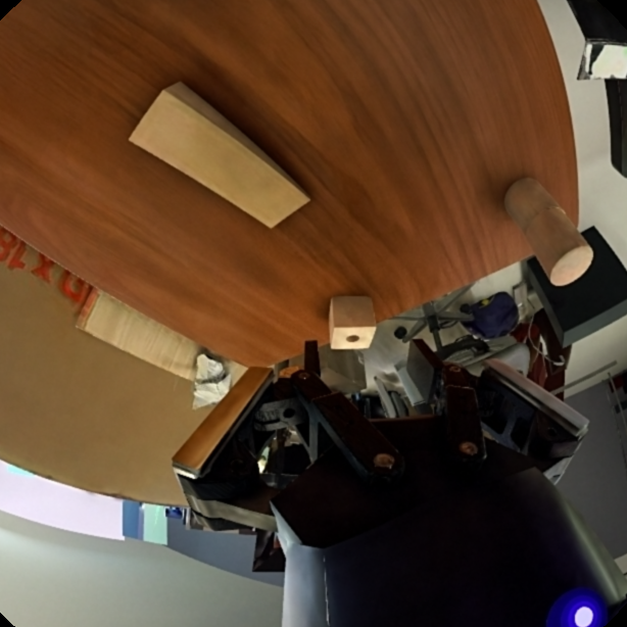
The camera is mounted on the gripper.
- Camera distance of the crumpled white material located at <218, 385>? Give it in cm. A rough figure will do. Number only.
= 30
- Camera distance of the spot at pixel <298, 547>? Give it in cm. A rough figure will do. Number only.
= 5
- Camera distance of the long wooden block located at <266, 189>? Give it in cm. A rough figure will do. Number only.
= 14
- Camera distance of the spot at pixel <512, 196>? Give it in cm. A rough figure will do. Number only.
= 13
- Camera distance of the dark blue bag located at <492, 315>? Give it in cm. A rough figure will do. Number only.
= 136
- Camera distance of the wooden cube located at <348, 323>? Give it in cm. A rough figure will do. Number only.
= 20
